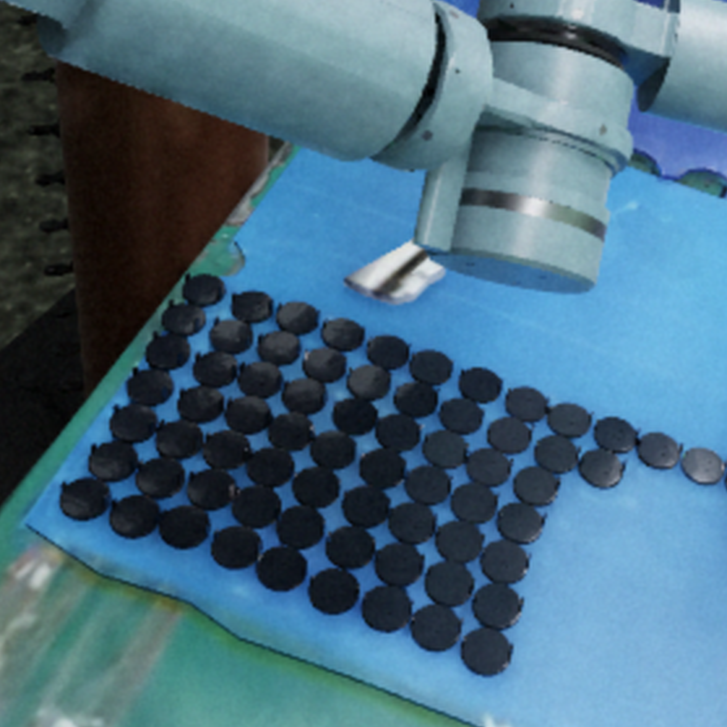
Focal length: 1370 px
what is distance of point (x=285, y=485) to the camera
Answer in a sentence. Answer: It's roughly 65.8 centimeters from the lens.
Verify: point (x=488, y=381) has smaller depth from the camera than point (x=183, y=267). Answer: Yes.
When you look at this photo, can you tell me which of the two, point (x=725, y=308) or point (x=642, y=637), is positioned farther away from the camera that took it? Answer in a sentence. Answer: It would be point (x=725, y=308).
